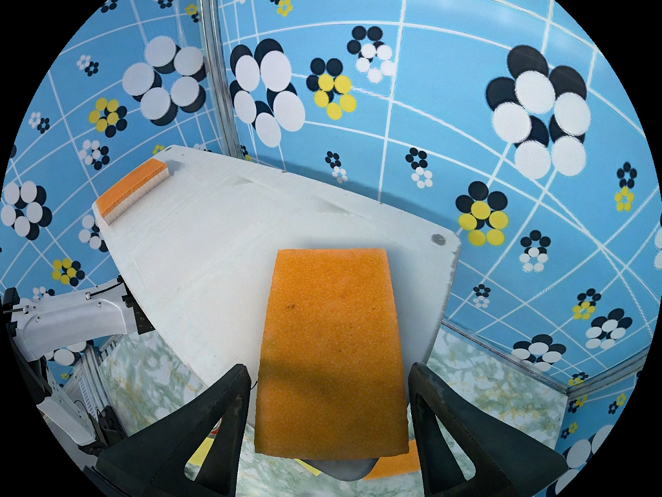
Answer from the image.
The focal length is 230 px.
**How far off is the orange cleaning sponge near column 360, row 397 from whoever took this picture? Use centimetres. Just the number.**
8.6

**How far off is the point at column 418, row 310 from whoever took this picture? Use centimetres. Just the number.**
13.5

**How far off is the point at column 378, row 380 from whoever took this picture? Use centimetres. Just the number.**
9.1

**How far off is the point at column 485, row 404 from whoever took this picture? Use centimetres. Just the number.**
33.6

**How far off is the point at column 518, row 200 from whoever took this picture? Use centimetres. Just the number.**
25.5

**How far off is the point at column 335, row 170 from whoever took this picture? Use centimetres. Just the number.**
45.0

